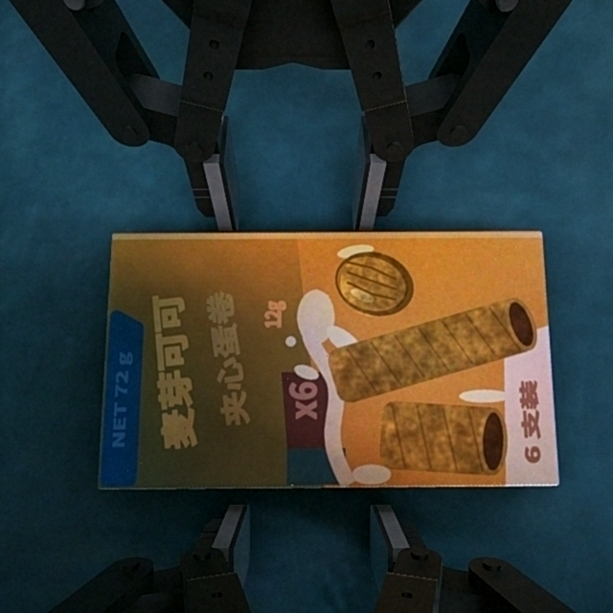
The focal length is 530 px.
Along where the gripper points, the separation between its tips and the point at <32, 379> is 0.8 inches.
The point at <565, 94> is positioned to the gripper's right.
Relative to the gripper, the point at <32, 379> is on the left.
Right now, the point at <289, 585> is 0.9 inches from the gripper tips.
